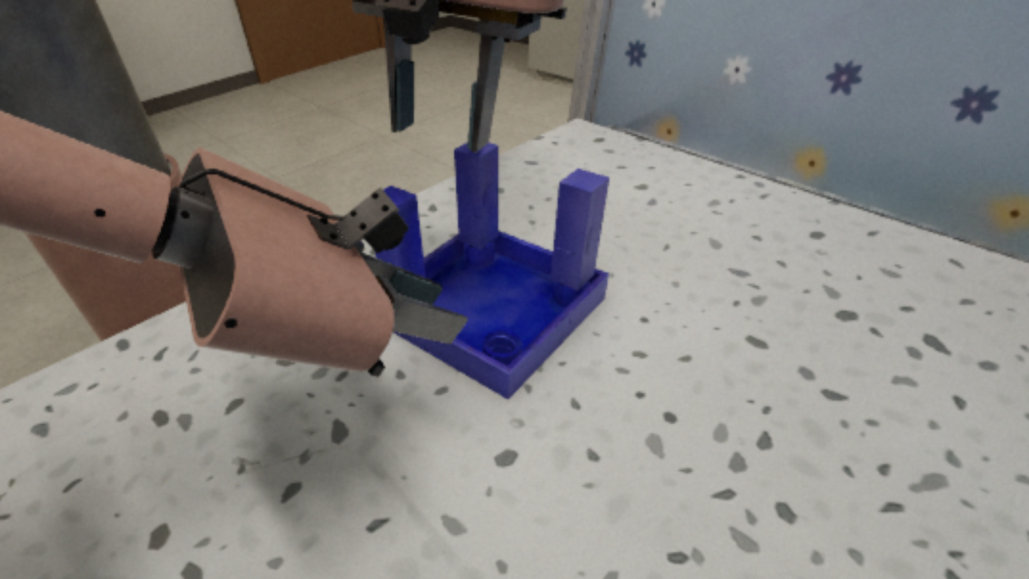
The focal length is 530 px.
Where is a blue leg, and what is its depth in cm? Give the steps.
Location: (579, 252)
Endpoints: (567, 285), (586, 170)
Apparent size = sqrt((586 - 567)^2 + (285 - 170)^2) = 117 px
Physical size: about 10.3 cm
Distance = focal length * physical size / apparent size = 530 * 10.3 / 117 = 46.7 cm
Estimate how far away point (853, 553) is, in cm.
33.1
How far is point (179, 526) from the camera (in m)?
0.372
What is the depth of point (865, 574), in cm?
32.2
